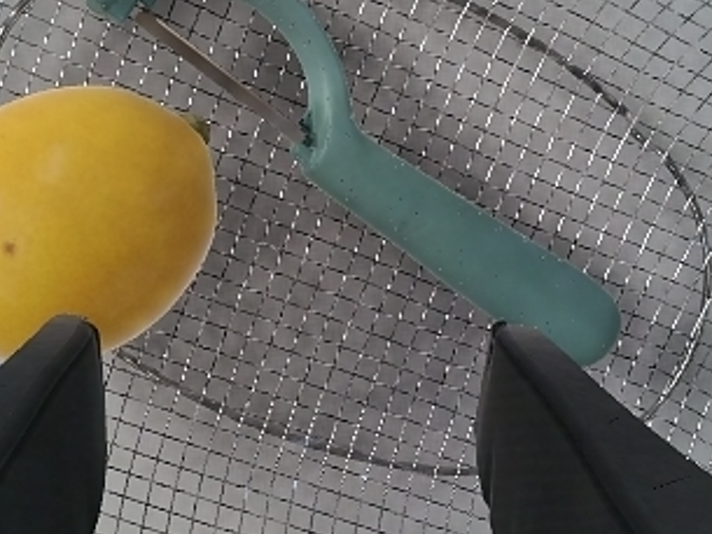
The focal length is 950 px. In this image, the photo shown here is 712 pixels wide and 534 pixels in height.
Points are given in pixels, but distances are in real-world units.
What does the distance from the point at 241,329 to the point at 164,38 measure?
0.283 feet

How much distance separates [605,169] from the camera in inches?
10.99

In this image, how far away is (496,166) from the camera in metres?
0.271

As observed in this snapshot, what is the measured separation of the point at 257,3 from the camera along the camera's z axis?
0.223 metres

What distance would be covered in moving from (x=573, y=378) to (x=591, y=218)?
0.600 ft

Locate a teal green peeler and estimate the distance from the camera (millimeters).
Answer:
(388, 190), 231 millimeters

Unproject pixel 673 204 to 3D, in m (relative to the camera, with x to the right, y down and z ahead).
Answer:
(0.093, -0.019, 0.287)

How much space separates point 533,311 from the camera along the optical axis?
0.810 ft

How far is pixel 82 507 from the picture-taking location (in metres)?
0.111

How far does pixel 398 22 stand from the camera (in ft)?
0.838

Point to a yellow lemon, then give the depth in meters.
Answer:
(73, 187), 0.177 meters

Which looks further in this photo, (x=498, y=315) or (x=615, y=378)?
(x=615, y=378)

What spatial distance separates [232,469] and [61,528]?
0.554 feet

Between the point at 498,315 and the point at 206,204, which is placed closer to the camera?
the point at 206,204

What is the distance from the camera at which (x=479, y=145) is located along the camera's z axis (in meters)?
0.268

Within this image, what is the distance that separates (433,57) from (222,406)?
0.111 metres

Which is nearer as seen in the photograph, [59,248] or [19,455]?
[19,455]

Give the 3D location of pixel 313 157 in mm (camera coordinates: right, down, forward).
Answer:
(-10, -27, 228)

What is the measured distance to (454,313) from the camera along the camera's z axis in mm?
277
